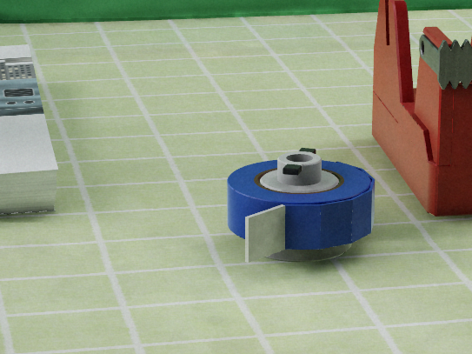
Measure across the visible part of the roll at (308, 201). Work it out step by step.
Actual size ≈ 6.4 cm
Edge pixels: (226, 217), (374, 190)
Size in the image = √((374 - 226)² + (217 - 190)²) = 150 px
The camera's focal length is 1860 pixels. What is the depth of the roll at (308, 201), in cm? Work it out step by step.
Distance = focal length · actual size / size in the image = 1860 · 6.4 / 150 = 79.4 cm
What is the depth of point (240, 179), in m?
0.800
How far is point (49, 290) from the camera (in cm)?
75.6
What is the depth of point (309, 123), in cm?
99.2
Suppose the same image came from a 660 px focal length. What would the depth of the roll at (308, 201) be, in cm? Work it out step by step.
Distance = focal length · actual size / size in the image = 660 · 6.4 / 150 = 28.2 cm
